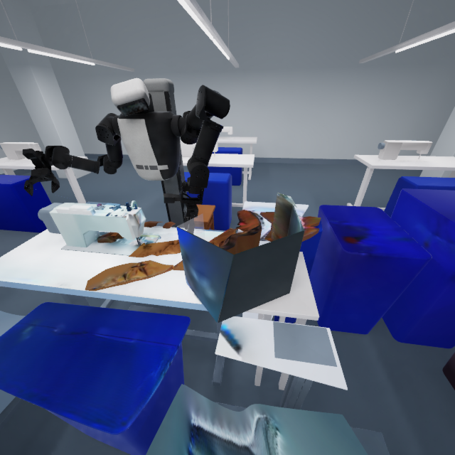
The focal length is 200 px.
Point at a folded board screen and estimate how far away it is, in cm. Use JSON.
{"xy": [225, 281], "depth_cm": 61.3}
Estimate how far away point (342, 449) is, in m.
0.57
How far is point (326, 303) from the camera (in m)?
1.31
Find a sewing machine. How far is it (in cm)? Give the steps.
Position in the image: (84, 226)
Endpoints: (99, 202), (100, 253)
Apparent size = √((100 - 99)² + (253 - 202)²) = 51 px
True size ≈ 26.2 cm
Depth = focal length × true size / apparent size = 200 × 26.2 / 51 = 102.7 cm
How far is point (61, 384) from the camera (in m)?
0.63
